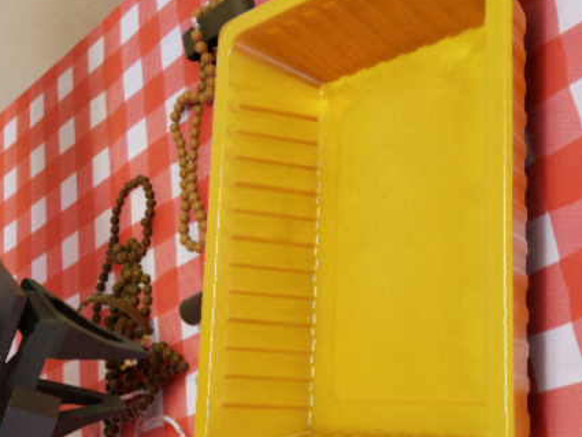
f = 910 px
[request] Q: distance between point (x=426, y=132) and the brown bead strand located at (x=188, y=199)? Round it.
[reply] 22 centimeters
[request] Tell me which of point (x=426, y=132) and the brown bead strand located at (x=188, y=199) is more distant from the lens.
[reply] The brown bead strand located at (x=188, y=199)
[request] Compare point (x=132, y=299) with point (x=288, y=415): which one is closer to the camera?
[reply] Point (x=288, y=415)
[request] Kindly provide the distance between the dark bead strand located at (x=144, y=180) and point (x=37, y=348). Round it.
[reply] 22 centimeters
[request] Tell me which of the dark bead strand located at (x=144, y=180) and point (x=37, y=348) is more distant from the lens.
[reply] The dark bead strand located at (x=144, y=180)
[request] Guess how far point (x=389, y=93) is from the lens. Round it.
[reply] 49 centimeters
